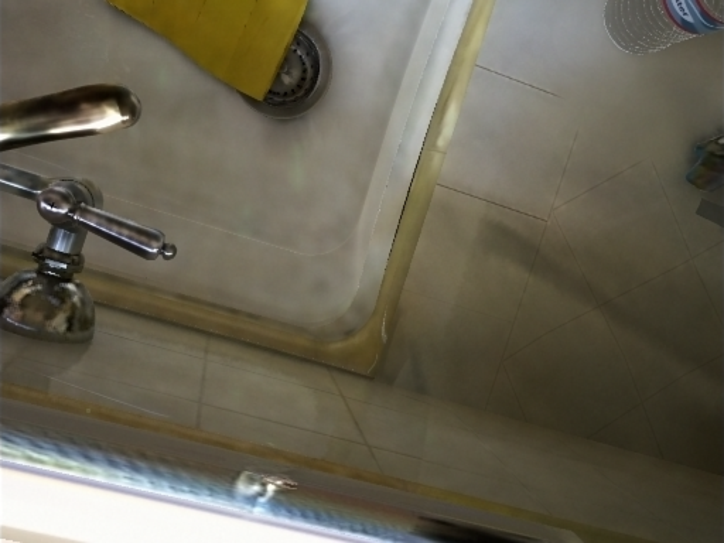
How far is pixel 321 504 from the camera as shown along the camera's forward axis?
1.147 ft

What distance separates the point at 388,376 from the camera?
67.7 centimetres

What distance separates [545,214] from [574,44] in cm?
15.5

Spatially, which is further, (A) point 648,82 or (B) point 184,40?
(B) point 184,40

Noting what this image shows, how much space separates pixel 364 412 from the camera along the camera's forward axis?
55.1 cm

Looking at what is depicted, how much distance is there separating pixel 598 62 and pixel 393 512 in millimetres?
486

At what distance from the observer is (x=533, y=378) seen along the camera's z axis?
70.2 cm

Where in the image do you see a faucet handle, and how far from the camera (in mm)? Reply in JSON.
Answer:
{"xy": [146, 239], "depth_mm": 441}

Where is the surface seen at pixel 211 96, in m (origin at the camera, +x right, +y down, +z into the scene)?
(-0.162, -0.188, 0.794)

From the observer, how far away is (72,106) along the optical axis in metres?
0.42

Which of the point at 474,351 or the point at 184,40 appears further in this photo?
the point at 184,40

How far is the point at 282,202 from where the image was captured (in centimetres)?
81.8

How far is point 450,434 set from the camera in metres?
0.57

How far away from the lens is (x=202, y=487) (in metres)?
0.34

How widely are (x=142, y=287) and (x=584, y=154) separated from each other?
420 millimetres

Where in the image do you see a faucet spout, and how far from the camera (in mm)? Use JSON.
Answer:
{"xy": [44, 113], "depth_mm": 421}

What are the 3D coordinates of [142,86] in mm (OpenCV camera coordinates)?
(-232, -194, 778)

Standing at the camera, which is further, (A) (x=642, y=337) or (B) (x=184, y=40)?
(B) (x=184, y=40)

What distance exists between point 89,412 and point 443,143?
0.40 metres
